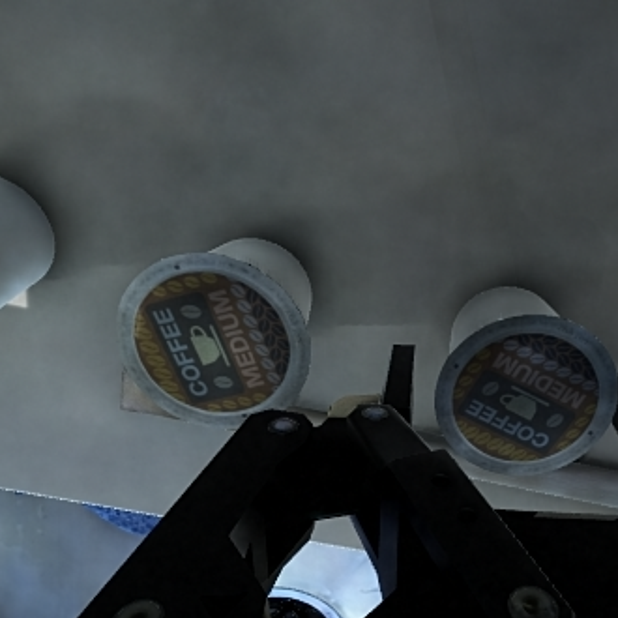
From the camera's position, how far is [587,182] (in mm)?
168

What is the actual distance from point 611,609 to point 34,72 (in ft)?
0.649

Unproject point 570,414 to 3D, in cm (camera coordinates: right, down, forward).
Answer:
(7.2, 2.9, 14.6)

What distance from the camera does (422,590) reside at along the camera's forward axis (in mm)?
79

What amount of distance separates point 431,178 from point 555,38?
51mm

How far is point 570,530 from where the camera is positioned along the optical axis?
8.6 cm

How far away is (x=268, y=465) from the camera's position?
10.5 centimetres

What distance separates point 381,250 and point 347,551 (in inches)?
13.52

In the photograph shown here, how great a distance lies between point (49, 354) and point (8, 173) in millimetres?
61

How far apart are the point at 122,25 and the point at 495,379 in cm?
14.1

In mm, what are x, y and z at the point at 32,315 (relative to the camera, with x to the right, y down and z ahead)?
(-90, 4, 218)

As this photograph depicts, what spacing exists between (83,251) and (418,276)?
109 mm

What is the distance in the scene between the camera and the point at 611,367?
140mm

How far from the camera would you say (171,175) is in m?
0.192

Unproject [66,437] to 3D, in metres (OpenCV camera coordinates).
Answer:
(-0.088, 0.050, 0.235)

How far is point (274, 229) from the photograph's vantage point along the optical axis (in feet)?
0.629

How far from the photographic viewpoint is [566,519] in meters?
0.089

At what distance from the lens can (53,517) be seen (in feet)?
1.582
